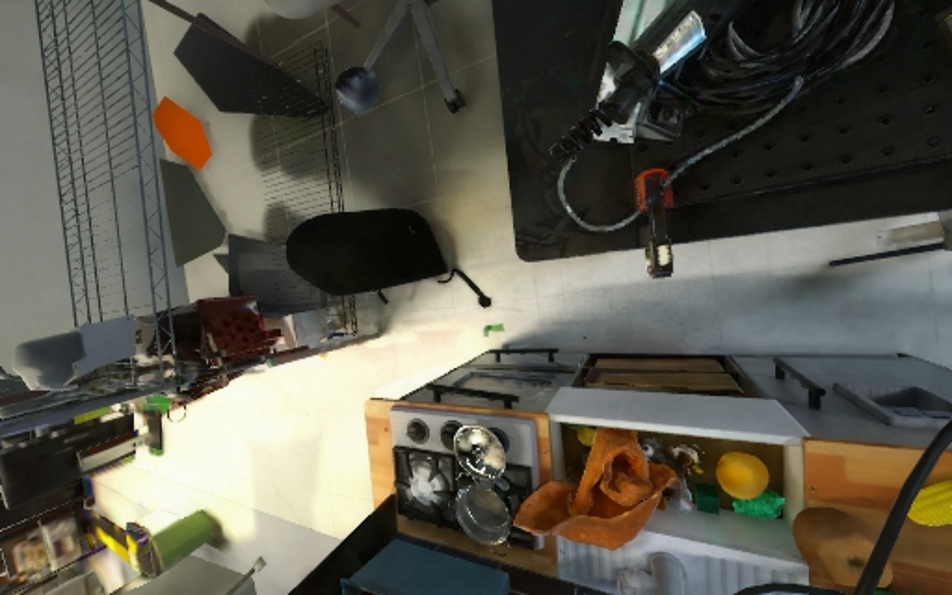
the steel lid at (473, 447) span across (inches) = 3.9
deeper of the steel pan at (476, 519) and the orange cloth towel = steel pan
